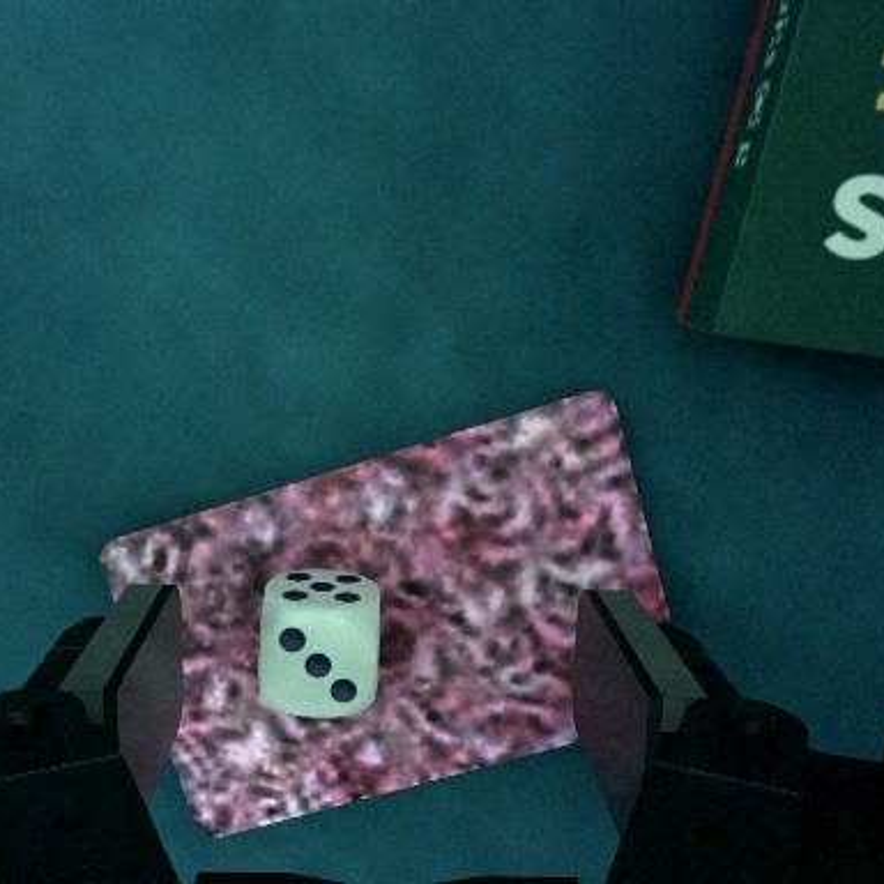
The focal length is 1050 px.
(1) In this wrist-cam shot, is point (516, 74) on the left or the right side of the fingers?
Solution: right
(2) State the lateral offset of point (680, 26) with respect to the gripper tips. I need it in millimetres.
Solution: right by 43 millimetres
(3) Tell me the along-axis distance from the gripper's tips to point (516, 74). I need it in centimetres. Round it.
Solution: 2 centimetres
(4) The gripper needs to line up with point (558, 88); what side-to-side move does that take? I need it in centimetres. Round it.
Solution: right by 3 centimetres
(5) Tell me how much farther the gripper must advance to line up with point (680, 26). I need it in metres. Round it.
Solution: 0.02 metres
